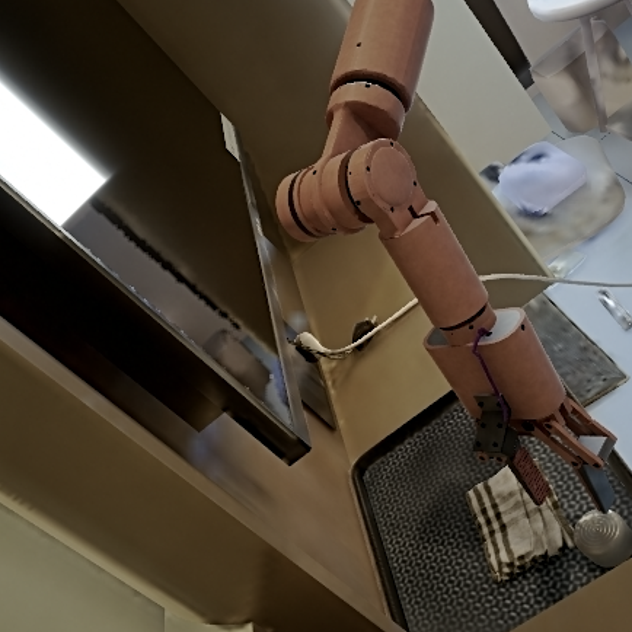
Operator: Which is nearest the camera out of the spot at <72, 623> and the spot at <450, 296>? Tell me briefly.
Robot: The spot at <72, 623>, by the look of it.
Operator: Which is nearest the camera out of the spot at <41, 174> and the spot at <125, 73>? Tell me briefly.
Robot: The spot at <41, 174>, by the look of it.
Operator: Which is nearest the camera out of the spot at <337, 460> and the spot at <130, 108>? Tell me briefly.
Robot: The spot at <130, 108>, by the look of it.
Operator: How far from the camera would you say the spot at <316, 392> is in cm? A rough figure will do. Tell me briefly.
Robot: Roughly 112 cm.
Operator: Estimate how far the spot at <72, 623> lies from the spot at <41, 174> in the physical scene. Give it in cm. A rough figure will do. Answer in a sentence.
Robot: The distance is about 31 cm.
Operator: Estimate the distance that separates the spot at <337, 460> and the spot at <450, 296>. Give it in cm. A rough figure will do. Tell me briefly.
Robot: About 49 cm, straight-line.
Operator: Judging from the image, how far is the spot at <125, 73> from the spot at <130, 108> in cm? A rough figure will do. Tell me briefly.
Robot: roughly 13 cm
